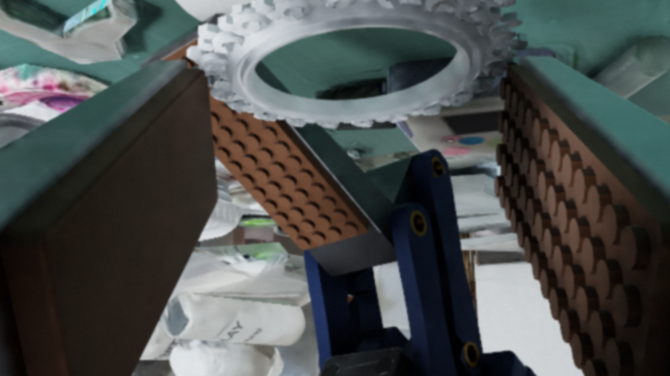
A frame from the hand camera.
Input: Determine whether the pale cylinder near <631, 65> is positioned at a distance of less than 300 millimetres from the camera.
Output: Yep
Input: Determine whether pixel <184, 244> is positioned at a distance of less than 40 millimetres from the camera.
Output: Nope
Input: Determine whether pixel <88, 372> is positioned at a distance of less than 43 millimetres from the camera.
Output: Nope
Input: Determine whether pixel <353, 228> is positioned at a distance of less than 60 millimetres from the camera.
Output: Nope
